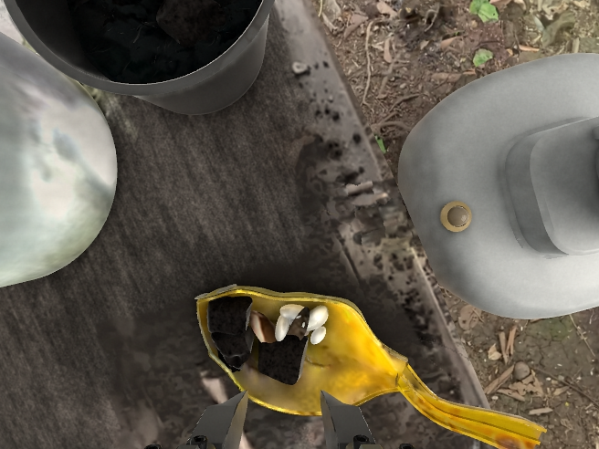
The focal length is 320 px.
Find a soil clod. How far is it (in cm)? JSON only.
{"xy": [282, 357], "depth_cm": 22.6}
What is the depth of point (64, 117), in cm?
19.5
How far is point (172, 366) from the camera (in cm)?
25.3
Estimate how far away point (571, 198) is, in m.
0.573
